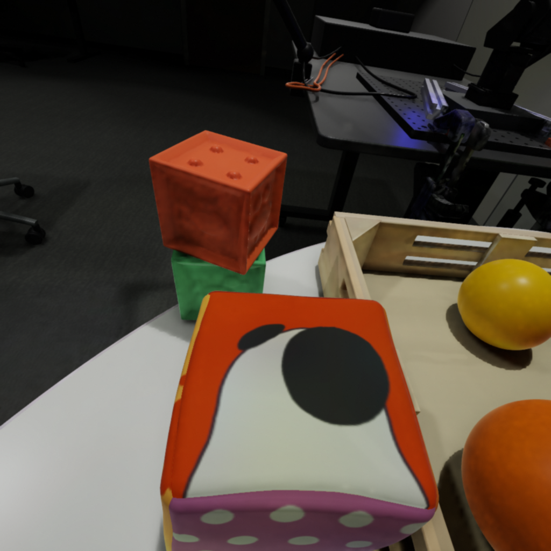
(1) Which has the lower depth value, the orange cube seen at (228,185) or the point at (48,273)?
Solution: orange cube seen at (228,185)
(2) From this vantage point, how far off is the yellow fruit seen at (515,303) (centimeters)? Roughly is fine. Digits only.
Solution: 19
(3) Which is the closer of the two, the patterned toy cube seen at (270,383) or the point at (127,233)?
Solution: patterned toy cube seen at (270,383)
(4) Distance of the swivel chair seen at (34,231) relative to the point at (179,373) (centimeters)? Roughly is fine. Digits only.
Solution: 147
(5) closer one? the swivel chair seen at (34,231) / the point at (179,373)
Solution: point at (179,373)
